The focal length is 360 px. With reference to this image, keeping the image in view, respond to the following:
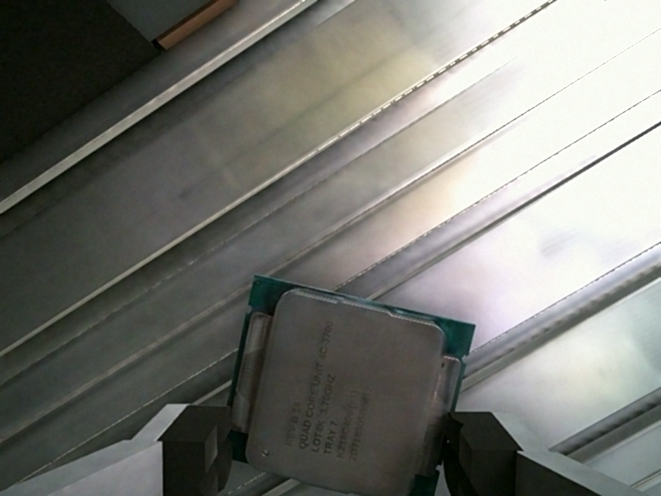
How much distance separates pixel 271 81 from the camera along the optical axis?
10.8 cm

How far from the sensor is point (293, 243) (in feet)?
0.365

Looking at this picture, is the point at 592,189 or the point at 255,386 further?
the point at 592,189

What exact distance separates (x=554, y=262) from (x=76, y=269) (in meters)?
0.151

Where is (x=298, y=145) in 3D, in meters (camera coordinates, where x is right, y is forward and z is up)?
(-0.010, 0.109, 0.031)

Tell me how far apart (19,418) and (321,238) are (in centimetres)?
11.7

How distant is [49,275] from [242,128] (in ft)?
0.258

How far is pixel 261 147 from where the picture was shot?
11.0 cm

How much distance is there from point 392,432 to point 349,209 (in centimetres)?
6.2

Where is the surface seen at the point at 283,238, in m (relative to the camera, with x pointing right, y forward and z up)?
(-0.015, 0.111, 0.003)

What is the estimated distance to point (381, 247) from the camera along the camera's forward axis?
0.362 ft

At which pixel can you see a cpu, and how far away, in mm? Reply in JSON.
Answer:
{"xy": [306, 399], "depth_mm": 81}

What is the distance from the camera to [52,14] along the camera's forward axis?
0.078 meters

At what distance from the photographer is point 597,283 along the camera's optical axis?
11.7 centimetres

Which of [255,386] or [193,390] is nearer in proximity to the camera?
[255,386]

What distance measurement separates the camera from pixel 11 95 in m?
0.091

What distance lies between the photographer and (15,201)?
0.118 meters
